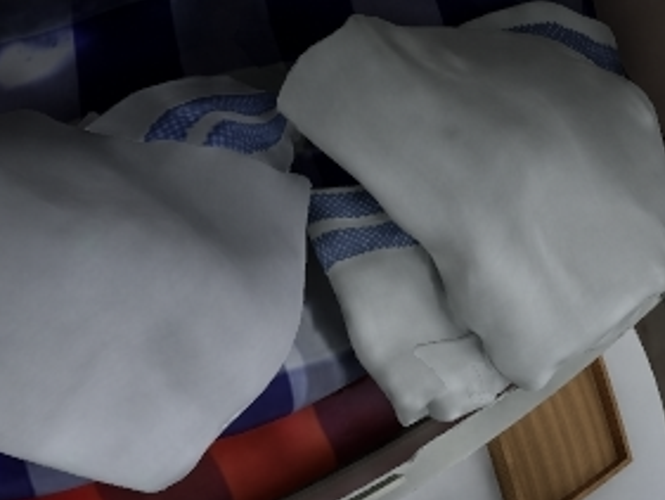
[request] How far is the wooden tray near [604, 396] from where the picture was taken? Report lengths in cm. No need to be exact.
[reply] 60 cm
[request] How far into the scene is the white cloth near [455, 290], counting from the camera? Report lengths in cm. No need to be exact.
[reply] 18 cm
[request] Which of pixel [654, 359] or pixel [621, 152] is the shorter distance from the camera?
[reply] pixel [621, 152]
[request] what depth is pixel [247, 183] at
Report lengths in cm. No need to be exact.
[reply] 16 cm
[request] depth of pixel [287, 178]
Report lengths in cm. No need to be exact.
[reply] 17 cm
